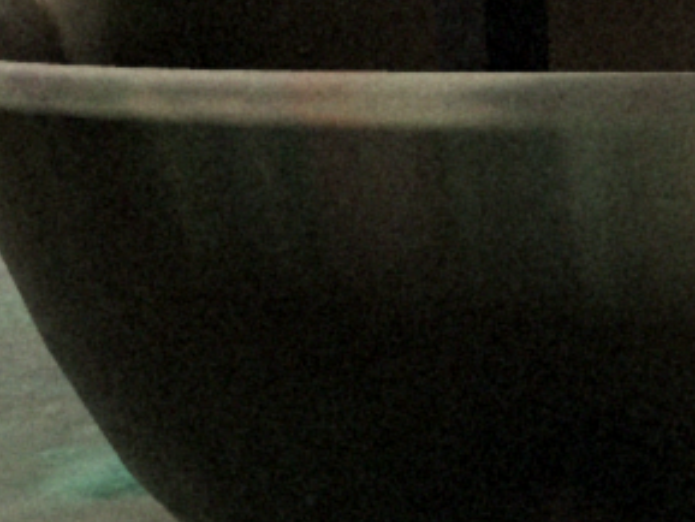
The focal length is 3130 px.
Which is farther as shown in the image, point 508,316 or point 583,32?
point 583,32

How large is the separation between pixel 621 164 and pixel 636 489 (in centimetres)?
4.3

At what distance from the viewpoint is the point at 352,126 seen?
0.352 metres

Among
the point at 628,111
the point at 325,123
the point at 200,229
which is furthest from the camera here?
the point at 200,229

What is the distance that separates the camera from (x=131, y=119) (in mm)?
374

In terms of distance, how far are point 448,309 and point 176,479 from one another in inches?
2.90

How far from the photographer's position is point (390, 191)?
355 mm

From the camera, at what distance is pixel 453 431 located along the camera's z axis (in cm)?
36.8

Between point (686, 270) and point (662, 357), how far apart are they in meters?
0.012

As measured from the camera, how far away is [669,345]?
0.346 meters

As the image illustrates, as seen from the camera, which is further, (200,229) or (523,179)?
(200,229)

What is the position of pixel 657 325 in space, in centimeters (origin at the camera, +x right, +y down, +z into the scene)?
(3.4, 0.7, 34.5)

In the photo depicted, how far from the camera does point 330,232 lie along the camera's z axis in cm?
36.2

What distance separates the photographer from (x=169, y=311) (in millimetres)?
390

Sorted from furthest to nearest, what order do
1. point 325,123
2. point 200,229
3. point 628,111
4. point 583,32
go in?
point 583,32 → point 200,229 → point 325,123 → point 628,111

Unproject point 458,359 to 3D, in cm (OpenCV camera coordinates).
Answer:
(1.3, 1.1, 36.2)

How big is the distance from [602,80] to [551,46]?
29.1 cm

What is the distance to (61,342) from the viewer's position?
42.6 cm

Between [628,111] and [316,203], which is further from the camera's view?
[316,203]

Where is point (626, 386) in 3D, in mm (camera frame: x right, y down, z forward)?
(31, 14, 351)

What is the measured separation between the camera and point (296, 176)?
361mm

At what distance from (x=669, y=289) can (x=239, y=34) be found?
24.5cm

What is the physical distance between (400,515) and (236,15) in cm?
20.9
